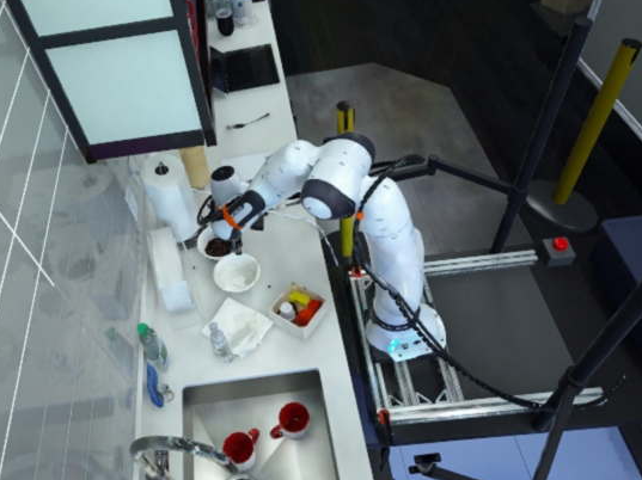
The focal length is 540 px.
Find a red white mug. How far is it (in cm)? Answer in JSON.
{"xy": [300, 416], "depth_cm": 163.4}
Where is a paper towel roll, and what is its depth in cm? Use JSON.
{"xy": [167, 201], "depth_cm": 173.1}
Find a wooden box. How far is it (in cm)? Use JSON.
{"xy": [282, 324], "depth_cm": 165.0}
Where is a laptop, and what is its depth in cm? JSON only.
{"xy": [250, 67], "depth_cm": 255.5}
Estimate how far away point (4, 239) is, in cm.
89.4
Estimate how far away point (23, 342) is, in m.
0.91
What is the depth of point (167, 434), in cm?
151.5
